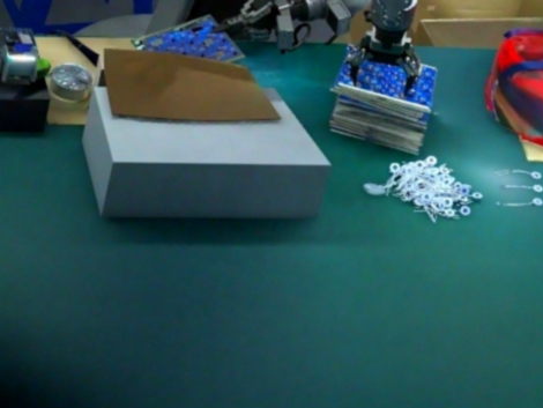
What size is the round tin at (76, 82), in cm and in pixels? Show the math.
Real size: about 7.5 cm
Edges: (49, 82), (92, 82)
Size in pixels = 92 - 49 = 43 px
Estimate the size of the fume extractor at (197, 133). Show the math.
Real size: about 38.4 cm
Edges: (83, 132), (308, 134)
Size in pixels = sqrt((308 - 83)^2 + (134 - 132)^2) = 225 px
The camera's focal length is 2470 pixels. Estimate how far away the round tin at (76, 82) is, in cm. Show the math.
Distance = focal length * real size / size in pixels = 2470 * 7.5 / 43 = 430.8 cm
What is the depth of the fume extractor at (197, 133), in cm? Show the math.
Distance = focal length * real size / size in pixels = 2470 * 38.4 / 225 = 421.5 cm
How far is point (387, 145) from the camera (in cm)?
445.5
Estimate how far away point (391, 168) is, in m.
4.404
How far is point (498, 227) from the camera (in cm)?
436.0
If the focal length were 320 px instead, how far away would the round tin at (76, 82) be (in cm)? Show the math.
Distance = focal length * real size / size in pixels = 320 * 7.5 / 43 = 55.8 cm
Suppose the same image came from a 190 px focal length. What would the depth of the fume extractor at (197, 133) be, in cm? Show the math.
Distance = focal length * real size / size in pixels = 190 * 38.4 / 225 = 32.4 cm
